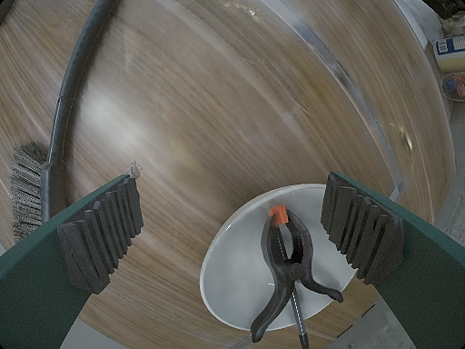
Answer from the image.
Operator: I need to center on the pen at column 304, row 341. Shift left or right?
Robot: Right, no doubt.
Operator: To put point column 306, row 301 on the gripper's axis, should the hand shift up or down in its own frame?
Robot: You'd move down.
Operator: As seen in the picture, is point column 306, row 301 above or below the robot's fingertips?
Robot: Point column 306, row 301 appears below the robot's fingertips in the picture.
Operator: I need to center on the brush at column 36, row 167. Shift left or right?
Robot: Left, no doubt.
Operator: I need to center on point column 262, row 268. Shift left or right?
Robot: Right, no doubt.
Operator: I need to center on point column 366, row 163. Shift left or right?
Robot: Right, no doubt.
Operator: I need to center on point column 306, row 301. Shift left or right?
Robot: Right, no doubt.
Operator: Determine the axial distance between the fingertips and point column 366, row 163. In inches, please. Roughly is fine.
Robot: That'd be 5in.
